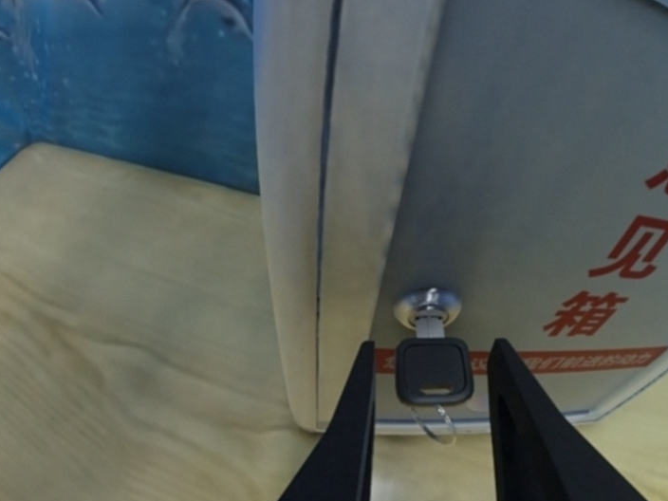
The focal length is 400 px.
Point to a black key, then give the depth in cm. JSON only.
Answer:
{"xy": [433, 365], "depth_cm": 10.4}

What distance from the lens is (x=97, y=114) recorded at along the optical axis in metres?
0.334

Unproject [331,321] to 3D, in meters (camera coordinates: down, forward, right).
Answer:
(0.022, 0.122, -0.001)

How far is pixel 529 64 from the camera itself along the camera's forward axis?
6.1cm

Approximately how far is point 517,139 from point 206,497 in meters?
0.231

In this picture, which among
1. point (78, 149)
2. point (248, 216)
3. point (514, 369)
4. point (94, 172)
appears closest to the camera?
point (514, 369)

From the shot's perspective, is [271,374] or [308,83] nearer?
[308,83]

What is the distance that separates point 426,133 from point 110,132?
1.252ft

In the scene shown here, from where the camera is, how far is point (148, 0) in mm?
222

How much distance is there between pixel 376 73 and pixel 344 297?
6.5 centimetres

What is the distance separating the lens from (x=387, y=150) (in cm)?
7.5

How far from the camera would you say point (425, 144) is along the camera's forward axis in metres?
0.077

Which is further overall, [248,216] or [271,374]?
[248,216]

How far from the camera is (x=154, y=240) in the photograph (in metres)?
0.316

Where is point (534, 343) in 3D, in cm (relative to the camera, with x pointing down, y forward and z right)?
(3.5, 13.4, 7.4)

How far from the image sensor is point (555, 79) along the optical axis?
0.062 meters

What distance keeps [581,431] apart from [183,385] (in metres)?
0.272

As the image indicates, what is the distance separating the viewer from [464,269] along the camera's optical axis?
0.342 feet
